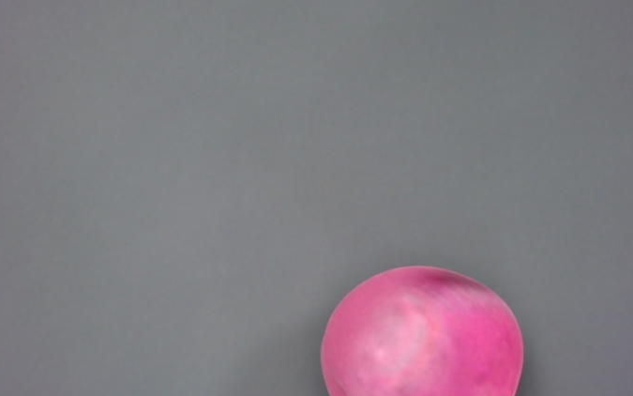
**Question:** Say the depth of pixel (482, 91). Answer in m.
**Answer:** It's 0.329 metres away.

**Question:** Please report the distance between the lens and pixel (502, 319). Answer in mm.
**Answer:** I'd say 221 millimetres.

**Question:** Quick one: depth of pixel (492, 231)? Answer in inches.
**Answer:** Looks like 11.7 inches.

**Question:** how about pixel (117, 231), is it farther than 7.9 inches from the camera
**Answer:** Yes

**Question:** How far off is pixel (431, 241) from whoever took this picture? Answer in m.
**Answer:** About 0.295 metres from the camera.

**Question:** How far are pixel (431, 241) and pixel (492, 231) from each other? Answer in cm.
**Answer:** Around 3.0 centimetres.

